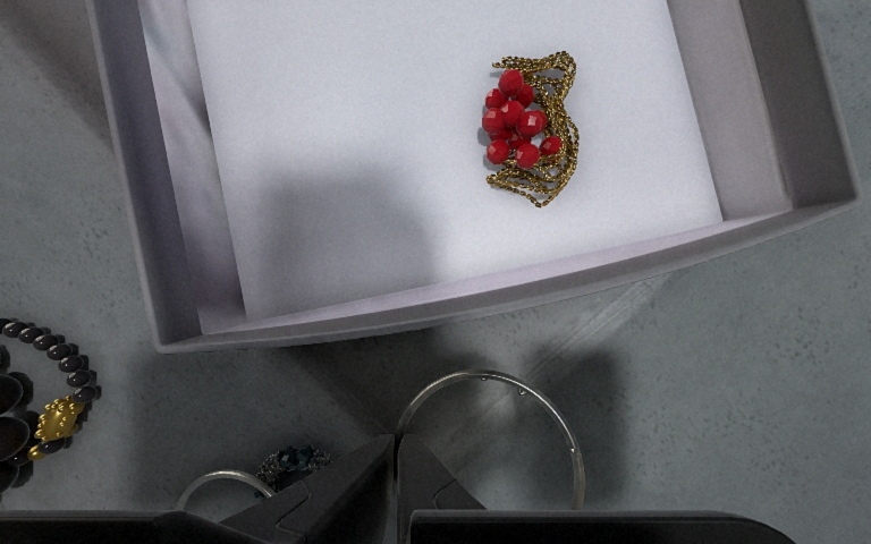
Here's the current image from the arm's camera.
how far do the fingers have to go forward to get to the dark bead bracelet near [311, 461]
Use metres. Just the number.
0.026
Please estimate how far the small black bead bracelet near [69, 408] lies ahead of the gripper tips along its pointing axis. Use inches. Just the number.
1.0
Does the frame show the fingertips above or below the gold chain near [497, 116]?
below
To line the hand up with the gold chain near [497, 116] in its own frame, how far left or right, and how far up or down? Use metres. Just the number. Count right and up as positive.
[0.033, 0.109]
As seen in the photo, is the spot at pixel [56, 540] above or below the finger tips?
below
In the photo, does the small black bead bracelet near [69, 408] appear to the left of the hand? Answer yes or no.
yes
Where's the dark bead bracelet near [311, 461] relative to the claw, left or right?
left
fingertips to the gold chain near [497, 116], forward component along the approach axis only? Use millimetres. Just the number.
12
